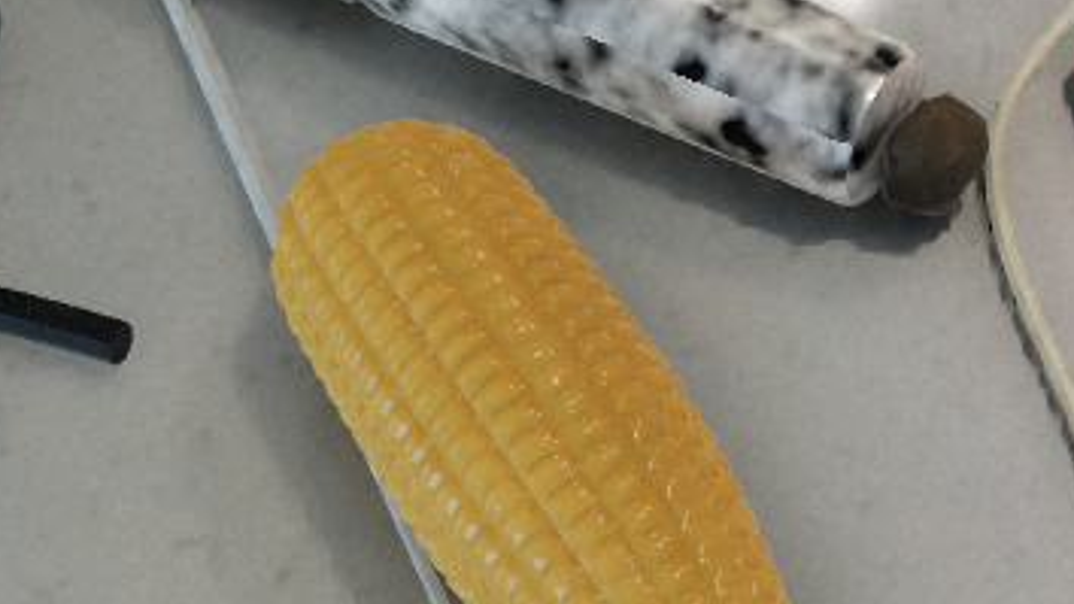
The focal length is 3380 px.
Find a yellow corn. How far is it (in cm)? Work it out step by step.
Position in the image: (505, 505)
Opposite edges: (420, 543), (673, 374)
Size in pixels = sqrt((673 - 420)^2 + (543 - 374)^2) = 304 px
Real size: about 4.2 cm
Depth = focal length * real size / size in pixels = 3380 * 4.2 / 304 = 46.7 cm
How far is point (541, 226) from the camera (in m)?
0.48
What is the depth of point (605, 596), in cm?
44.1
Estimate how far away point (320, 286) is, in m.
0.48
